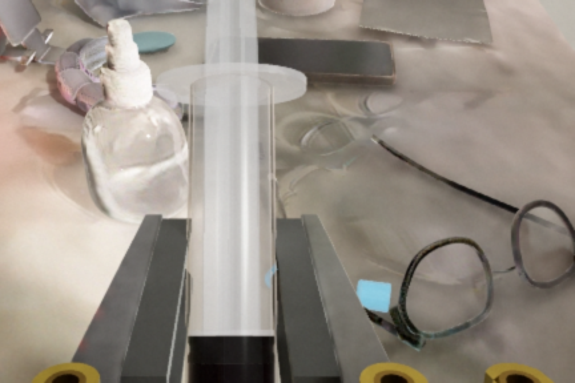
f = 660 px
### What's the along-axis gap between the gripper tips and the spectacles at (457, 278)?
~12.2 centimetres

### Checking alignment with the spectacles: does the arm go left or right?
right

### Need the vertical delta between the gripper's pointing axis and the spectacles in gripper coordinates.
7.0 centimetres down

